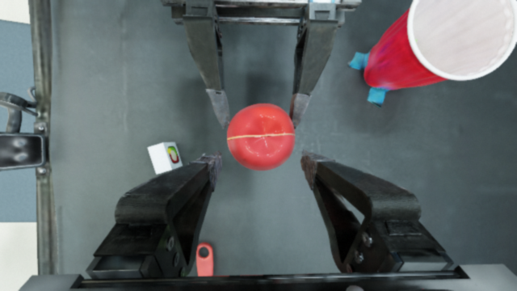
How far must you still advance to be level with the spot at pixel <497, 60> in cm?
5.8

How far must you still advance to be level with the spot at pixel <438, 148> in cm?
10.7

How far must you still advance to be level with the spot at pixel <473, 70> in cm?
6.0

Which side of the fingers is the spot at pixel <438, 148> on, and how far over in cm? Positive means right.
27.5

For alignment with the spot at pixel <497, 60>, is a rightward move of the end effector required?
Yes.

